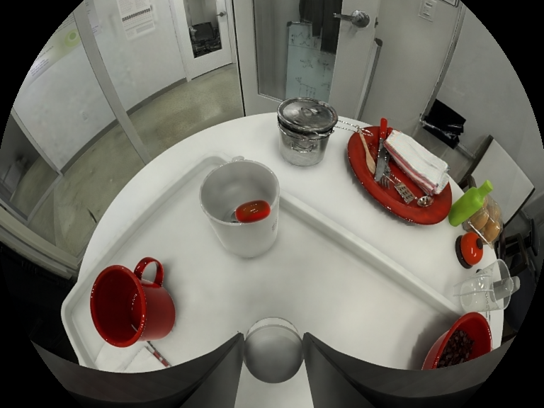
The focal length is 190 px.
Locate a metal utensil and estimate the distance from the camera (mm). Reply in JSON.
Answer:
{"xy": [405, 190], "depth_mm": 296}

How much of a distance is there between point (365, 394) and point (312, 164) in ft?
1.081

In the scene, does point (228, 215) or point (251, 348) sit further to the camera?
point (228, 215)

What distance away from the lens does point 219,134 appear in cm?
39.6

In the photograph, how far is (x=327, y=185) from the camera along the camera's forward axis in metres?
0.314

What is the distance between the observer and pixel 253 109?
1467 millimetres

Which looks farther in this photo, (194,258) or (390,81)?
(390,81)

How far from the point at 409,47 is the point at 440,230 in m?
0.931

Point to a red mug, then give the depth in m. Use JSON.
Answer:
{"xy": [117, 299], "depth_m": 0.171}

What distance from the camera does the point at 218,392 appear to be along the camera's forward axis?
40mm

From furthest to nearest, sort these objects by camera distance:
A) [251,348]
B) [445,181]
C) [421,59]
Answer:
[421,59] > [445,181] > [251,348]

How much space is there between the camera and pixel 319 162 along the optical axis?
0.335m

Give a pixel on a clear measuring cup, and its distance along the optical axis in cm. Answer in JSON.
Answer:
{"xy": [469, 289], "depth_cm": 14.7}

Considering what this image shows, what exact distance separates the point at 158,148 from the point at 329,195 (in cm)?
174.0

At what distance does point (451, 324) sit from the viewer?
0.540 feet

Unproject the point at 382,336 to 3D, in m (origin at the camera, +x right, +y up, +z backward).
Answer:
(0.147, -0.175, -0.180)

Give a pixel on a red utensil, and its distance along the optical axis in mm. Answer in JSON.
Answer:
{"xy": [250, 209], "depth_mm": 89}

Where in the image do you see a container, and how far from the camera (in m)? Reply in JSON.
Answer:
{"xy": [270, 358], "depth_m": 0.070}

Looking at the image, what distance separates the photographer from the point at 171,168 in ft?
1.130

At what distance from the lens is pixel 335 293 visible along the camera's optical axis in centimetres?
21.8

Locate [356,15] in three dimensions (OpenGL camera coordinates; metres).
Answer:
(0.377, 0.841, -0.490)

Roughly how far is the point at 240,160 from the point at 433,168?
376 mm
